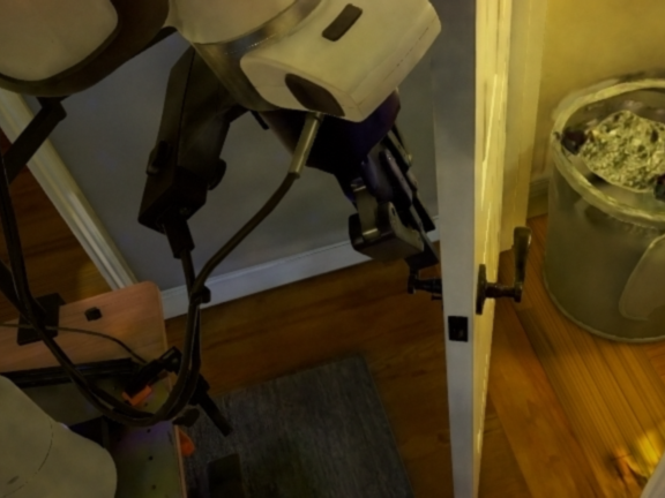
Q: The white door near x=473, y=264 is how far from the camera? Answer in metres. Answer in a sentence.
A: From where the picture was taken, the white door near x=473, y=264 is about 0.765 m away.
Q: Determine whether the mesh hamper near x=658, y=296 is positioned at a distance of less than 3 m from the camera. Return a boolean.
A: True
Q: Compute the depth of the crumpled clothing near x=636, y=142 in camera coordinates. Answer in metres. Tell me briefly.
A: The crumpled clothing near x=636, y=142 sits 1.639 m from the camera.
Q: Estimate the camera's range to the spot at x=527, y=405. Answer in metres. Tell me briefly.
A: The spot at x=527, y=405 sits 1.758 m from the camera.
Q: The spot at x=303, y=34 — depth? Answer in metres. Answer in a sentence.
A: The range from the camera to the spot at x=303, y=34 is 0.336 m.
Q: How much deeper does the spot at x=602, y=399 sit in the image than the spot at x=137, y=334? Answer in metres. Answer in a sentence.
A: Taking the spot at x=137, y=334 as the reference, the spot at x=602, y=399 is farther away by 0.650 m.
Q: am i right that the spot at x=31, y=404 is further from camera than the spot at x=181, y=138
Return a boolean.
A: True
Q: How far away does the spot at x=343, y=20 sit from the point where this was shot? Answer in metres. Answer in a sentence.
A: In camera coordinates, the spot at x=343, y=20 has a depth of 0.331 m.
